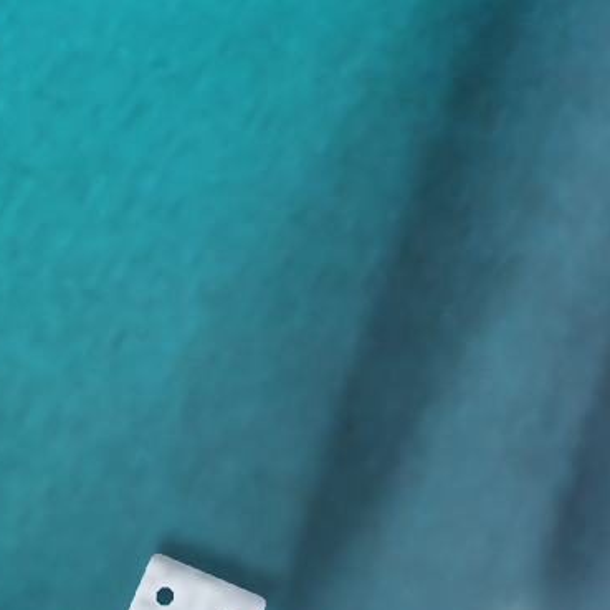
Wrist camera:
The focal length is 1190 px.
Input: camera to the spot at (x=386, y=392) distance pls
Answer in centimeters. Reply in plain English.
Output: From where the picture was taken, the spot at (x=386, y=392) is about 19.2 cm away.
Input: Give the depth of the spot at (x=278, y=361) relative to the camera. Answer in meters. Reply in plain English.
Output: The spot at (x=278, y=361) is at a depth of 0.193 m.
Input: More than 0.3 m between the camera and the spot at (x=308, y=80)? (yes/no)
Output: no
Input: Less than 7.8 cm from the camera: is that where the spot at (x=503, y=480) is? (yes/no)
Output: no
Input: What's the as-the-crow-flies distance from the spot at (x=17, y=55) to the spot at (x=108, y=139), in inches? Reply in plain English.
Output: distance from the spot at (x=17, y=55) to the spot at (x=108, y=139) is roughly 0.9 in
